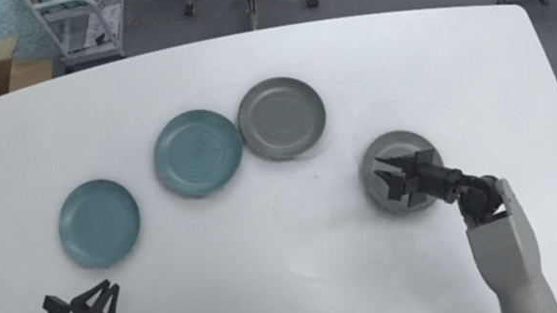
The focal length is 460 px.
the teal plate at 198,138, width
(in centimeters) Tell me briefly. Answer: Looks like 18.5cm.
Any idea how wide the grey plate at 296,114 is, in centimeters? Tell me briefly. Answer: Probably around 18.1cm.
If I'm looking through this camera, how far away is the grey plate at 296,114, in centimeters? Tell me briefly. Answer: Depth: 96.4cm.
